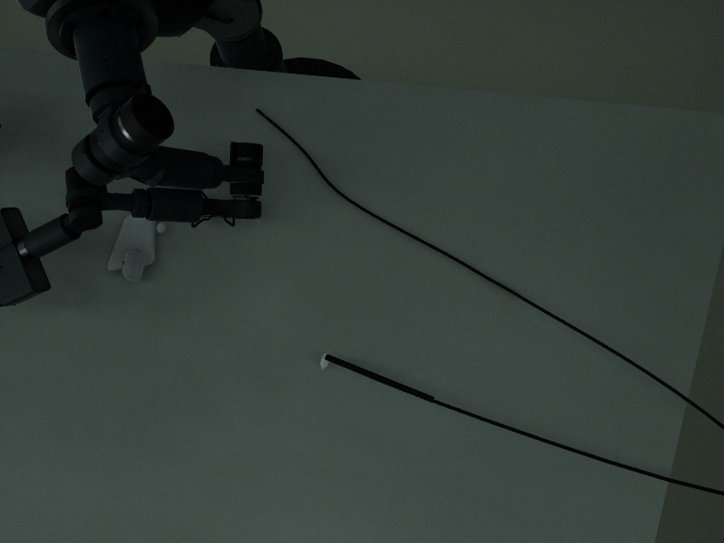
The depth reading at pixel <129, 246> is 1507 millimeters.
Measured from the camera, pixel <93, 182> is 1183 millimeters away.
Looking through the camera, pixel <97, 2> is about 1153 millimeters away.
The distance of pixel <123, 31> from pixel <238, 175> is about 333 millimeters.
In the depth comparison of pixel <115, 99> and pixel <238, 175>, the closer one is pixel <115, 99>.
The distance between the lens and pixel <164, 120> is 1137 millimeters.
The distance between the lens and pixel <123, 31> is 1176 millimeters.
